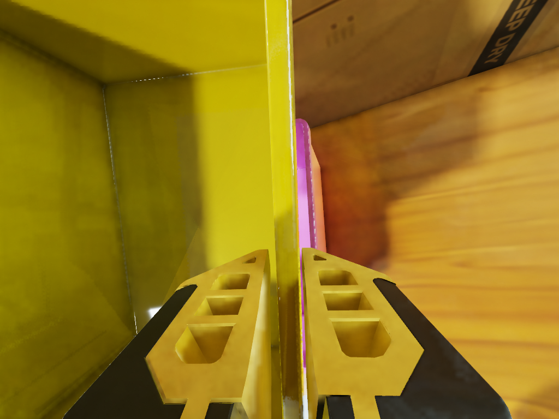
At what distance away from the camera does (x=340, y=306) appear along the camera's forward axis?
2.47 inches

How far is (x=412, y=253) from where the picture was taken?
344mm

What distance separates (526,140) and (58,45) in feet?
1.75

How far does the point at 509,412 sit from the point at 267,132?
20.5cm

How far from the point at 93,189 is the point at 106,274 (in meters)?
0.09

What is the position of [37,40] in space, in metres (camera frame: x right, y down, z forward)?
(-0.179, -0.126, 0.162)

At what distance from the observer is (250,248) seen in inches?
8.65

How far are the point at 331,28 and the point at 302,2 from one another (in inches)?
1.76

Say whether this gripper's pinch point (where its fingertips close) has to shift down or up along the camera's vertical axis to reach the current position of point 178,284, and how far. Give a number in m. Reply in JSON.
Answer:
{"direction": "down", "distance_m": 0.061}

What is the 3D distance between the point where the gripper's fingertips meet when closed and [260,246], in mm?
125

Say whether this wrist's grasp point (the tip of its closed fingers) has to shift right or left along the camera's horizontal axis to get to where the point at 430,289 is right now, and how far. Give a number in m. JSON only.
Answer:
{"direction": "right", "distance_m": 0.225}

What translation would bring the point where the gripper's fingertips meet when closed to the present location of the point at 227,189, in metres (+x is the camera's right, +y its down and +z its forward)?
(-0.054, -0.040, 0.120)

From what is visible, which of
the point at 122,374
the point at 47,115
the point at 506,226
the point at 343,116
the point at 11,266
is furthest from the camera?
the point at 343,116

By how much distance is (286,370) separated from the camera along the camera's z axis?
0.236 ft

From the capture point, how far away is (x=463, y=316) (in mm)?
310

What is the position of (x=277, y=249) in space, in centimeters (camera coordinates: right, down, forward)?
(-0.1, 1.2, 6.8)

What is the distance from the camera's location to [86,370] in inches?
8.00

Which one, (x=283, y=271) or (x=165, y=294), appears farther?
(x=165, y=294)

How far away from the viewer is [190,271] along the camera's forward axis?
23.2cm

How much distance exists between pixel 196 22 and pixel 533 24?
394mm

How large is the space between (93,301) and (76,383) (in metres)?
0.07

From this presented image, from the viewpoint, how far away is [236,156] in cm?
21.1

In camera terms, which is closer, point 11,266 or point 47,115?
point 11,266

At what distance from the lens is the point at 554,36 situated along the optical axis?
0.28 metres

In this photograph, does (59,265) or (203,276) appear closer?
(203,276)

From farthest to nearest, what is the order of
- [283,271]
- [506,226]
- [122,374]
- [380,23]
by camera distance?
[506,226] → [380,23] → [283,271] → [122,374]

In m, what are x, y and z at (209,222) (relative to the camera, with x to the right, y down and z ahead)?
(-0.071, 0.013, 0.223)
